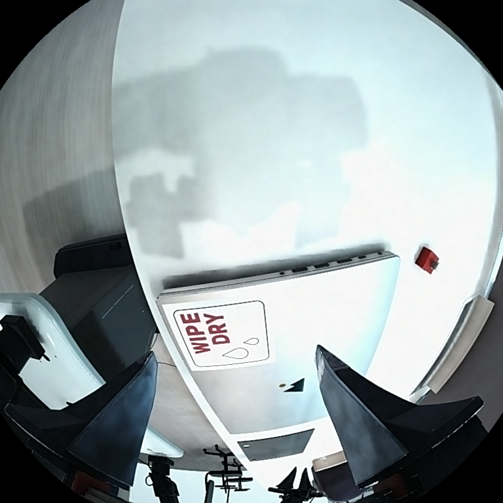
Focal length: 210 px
What is the projected distance from the fingertips to the red hook along the approach direction? approximately 8.2 cm
the point at (313,91) relative to the jaws, all three axes please right by 6.2 cm, up by 16.7 cm and forward by 8.0 cm
Can you confirm the laptop at (260,378) lies to the right of the end effector? Return a boolean. true
Compute the x-y correction (tool frame, no approach) needed to point the gripper at the red hook. right by 22.1 cm and up by 2.3 cm
How much approach distance remains between the fingertips and the laptop at (260,378)? approximately 7.0 cm
